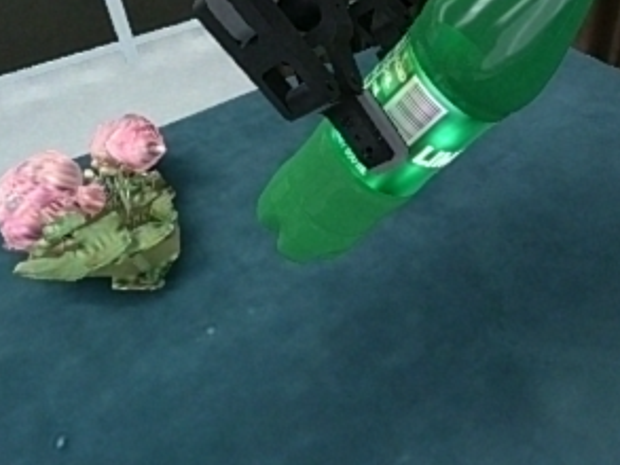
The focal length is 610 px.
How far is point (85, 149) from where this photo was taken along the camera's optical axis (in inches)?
77.54

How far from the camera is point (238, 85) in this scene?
2171 millimetres

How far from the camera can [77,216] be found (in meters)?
0.467

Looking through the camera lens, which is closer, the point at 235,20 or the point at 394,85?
the point at 235,20

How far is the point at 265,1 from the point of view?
22.4 cm

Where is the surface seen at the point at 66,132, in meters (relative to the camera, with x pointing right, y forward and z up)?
(-0.767, 2.052, 0.330)

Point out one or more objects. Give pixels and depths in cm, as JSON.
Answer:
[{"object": "green plastic bottle", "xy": [479, 13], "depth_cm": 22.7}, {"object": "pink flowers", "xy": [98, 242], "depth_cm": 45.2}]

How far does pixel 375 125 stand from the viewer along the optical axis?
26.4 centimetres

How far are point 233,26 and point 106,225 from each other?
0.888 ft

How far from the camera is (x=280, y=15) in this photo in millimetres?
228

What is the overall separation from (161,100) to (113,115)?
0.165 m

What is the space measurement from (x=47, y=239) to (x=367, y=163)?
27.6cm

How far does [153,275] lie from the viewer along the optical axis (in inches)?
18.54

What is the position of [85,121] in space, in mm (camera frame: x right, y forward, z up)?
(-722, 2089, 372)

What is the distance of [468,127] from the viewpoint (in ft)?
0.856

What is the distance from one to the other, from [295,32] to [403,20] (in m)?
0.092
